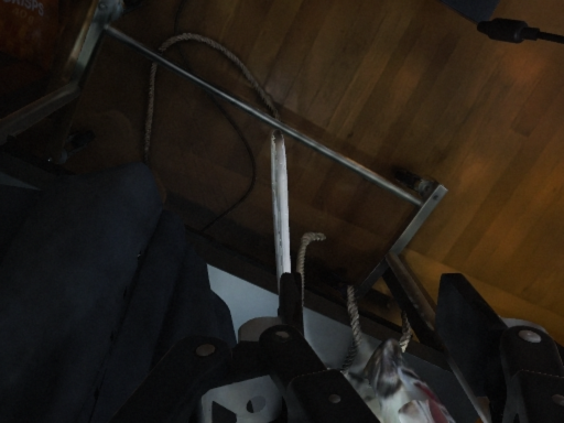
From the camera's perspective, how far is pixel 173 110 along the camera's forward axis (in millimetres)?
980

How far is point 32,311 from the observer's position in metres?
0.260

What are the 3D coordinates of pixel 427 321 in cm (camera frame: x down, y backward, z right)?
(18.5, -82.4, 24.7)

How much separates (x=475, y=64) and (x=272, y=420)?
1040 mm

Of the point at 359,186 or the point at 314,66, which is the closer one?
the point at 314,66

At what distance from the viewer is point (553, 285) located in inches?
49.68

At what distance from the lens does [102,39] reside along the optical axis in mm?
816

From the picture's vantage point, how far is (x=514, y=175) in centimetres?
112.2

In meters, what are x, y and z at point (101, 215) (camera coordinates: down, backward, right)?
(0.003, -0.354, -0.131)

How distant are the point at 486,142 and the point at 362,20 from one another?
39.1 cm

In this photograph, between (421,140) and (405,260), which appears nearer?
(421,140)

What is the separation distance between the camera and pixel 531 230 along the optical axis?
46.73 inches

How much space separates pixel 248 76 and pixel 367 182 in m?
0.351

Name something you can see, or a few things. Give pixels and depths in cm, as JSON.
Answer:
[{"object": "cord", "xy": [258, 88], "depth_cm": 96.9}, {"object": "white patterned cloth", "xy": [390, 386], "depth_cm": 51.8}, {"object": "white hanger", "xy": [277, 155], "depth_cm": 23.2}, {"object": "metal clothes rack", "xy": [68, 97], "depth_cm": 77.9}]

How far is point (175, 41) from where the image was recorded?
3.018 feet

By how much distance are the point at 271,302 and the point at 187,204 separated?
1.564ft

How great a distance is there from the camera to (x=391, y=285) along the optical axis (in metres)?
1.073

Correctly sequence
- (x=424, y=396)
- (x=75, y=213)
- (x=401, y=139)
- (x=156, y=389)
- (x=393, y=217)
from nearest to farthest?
(x=156, y=389)
(x=75, y=213)
(x=424, y=396)
(x=401, y=139)
(x=393, y=217)
